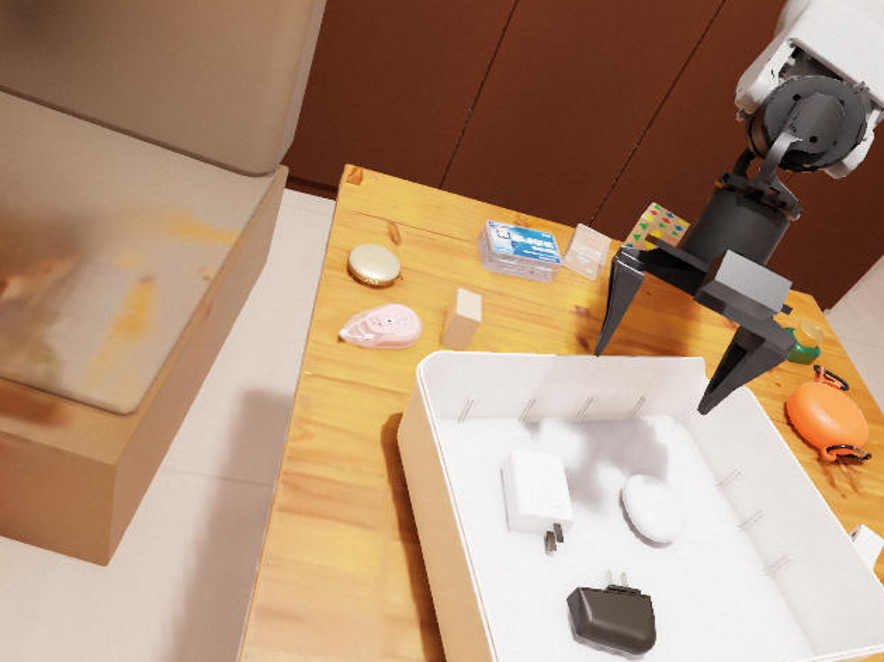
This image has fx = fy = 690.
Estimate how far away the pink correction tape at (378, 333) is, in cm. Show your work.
Actual size ~ 7.4 cm
Opposite edges: (344, 326), (421, 326)
Size in the image = 421 - 344 = 77 px
Distance = focal length * actual size / size in the image = 690 * 7.4 / 77 = 66.3 cm
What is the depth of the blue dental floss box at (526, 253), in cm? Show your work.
Actual size ~ 9.7 cm
Opposite edges: (478, 243), (561, 260)
Size in the image = sqrt((561 - 478)**2 + (260 - 243)**2) = 85 px
Distance = focal length * actual size / size in the image = 690 * 9.7 / 85 = 78.7 cm
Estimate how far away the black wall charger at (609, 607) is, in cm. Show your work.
Actual size ~ 6.2 cm
Opposite edges: (568, 595), (654, 621)
Size in the image = sqrt((654 - 568)**2 + (621 - 595)**2) = 90 px
Distance = focal length * actual size / size in the image = 690 * 6.2 / 90 = 47.5 cm
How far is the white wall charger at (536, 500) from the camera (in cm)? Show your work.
Actual size ~ 4.9 cm
Opposite edges: (507, 504), (568, 496)
Size in the image = sqrt((568 - 507)**2 + (504 - 496)**2) = 62 px
Distance = focal length * actual size / size in the image = 690 * 4.9 / 62 = 54.5 cm
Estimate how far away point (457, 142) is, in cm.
181.0
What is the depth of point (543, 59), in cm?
164.8
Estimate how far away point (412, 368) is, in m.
0.64
